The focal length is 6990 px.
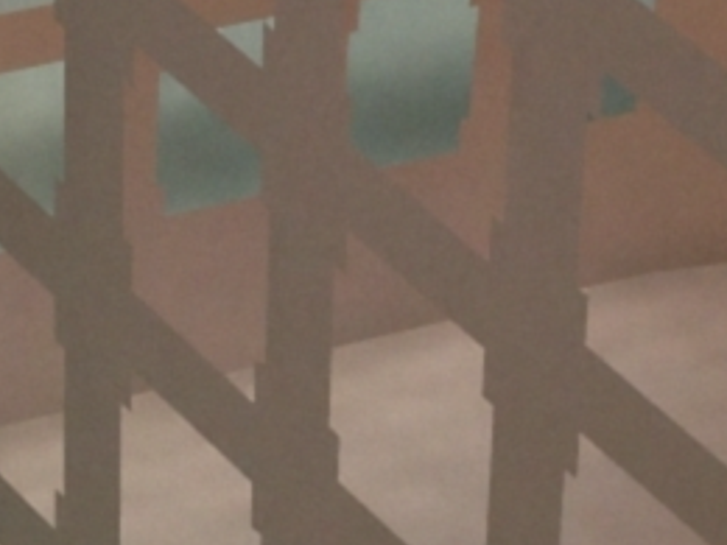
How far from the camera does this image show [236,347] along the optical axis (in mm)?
603

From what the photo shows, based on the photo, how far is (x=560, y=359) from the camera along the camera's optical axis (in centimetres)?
36.2

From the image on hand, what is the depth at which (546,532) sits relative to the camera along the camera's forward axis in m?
0.368

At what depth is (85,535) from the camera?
419mm

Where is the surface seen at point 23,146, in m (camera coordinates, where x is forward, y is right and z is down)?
(0.641, -0.031, -0.012)

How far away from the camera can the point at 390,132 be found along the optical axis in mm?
649

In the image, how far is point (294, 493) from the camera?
393 mm

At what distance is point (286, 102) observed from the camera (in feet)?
1.250

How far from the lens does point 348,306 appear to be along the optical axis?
60.8 centimetres

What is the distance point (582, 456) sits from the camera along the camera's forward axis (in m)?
0.595
